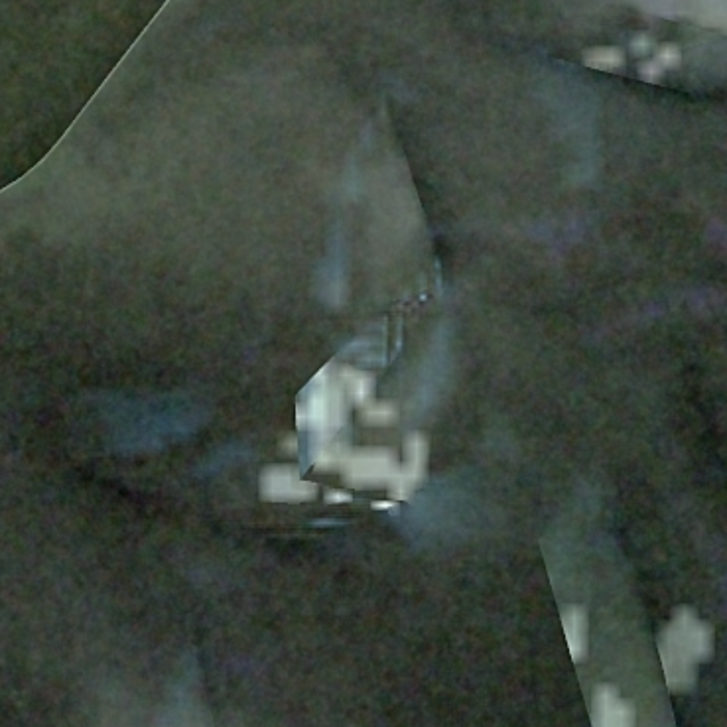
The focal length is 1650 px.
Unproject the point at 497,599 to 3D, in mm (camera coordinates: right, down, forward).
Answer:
(5, 10, 68)

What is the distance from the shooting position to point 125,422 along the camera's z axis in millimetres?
71

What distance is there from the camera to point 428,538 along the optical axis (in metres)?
0.069

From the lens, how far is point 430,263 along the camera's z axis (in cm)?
7.4

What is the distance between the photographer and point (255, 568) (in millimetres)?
70

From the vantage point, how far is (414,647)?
0.068 m

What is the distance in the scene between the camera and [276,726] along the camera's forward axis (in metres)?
0.067

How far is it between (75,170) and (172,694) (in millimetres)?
27

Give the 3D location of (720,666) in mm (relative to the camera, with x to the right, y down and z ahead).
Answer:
(15, 13, 70)

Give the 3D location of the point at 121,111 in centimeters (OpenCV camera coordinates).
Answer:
(-1.2, -1.3, 8.2)

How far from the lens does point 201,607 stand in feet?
0.231

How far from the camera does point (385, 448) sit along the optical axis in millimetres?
70

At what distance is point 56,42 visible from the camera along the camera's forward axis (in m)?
0.123
